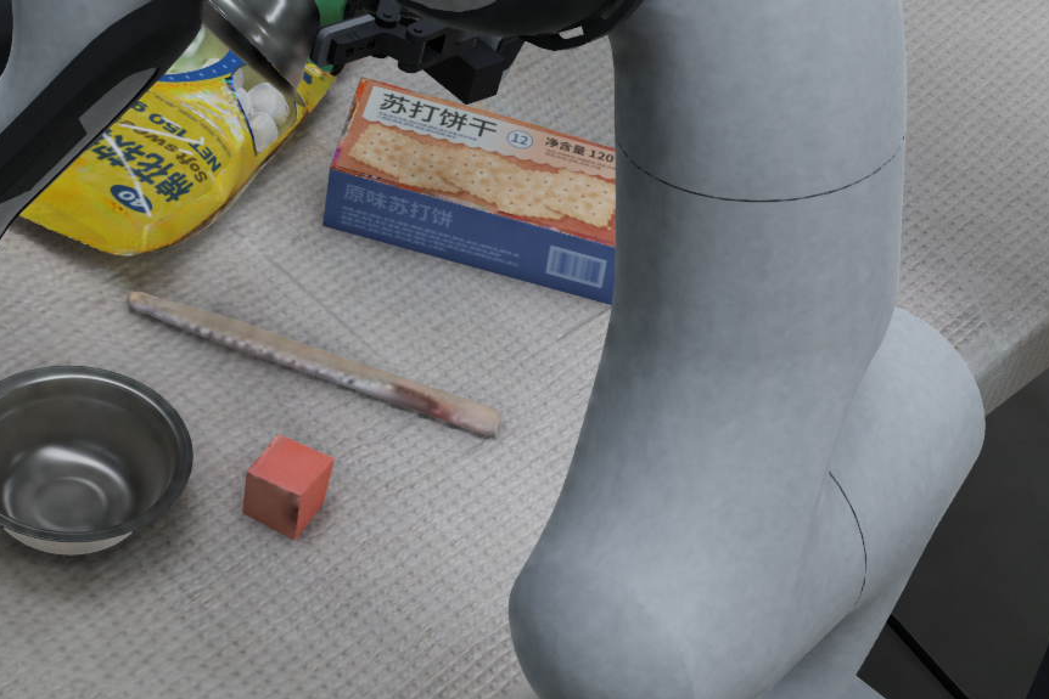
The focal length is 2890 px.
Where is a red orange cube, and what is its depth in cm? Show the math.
Pixel: (278, 473)
Opposite edges: (266, 524), (305, 446)
Span in the image = √((305 - 266)² + (524 - 446)²) = 87 px
Actual span ≈ 5.0 cm
Depth = focal length × actual span / span in the image = 2890 × 5.0 / 87 = 166.1 cm
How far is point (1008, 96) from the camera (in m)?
2.011
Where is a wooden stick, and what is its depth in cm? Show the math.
Pixel: (212, 323)
Opposite edges: (127, 296), (499, 425)
Span in the image = √((499 - 127)² + (425 - 296)²) = 394 px
Actual span ≈ 23.8 cm
Depth = focal length × actual span / span in the image = 2890 × 23.8 / 394 = 174.6 cm
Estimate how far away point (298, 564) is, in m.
1.618
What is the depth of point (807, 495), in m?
1.117
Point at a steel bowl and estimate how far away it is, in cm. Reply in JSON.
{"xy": [93, 484], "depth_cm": 163.5}
